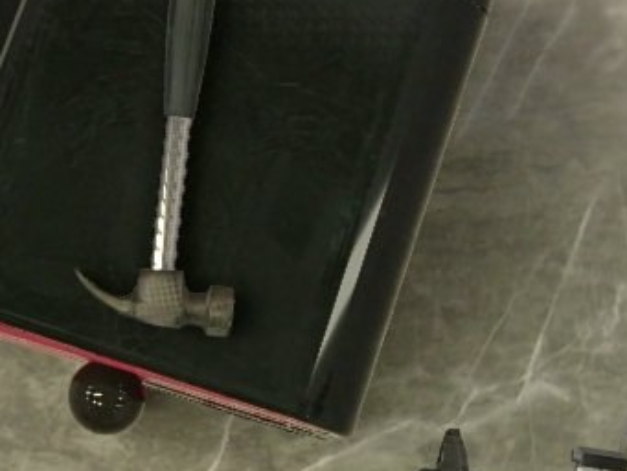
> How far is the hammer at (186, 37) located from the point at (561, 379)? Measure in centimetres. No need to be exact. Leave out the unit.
30
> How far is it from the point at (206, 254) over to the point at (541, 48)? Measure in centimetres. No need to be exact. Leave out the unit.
27
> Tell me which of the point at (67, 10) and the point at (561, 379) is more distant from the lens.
point at (561, 379)
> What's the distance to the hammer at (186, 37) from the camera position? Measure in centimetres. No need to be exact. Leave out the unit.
116
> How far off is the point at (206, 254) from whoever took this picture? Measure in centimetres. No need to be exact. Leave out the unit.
117
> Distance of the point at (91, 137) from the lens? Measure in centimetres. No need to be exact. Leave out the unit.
117
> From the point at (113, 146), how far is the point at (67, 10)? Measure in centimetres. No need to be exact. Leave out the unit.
6
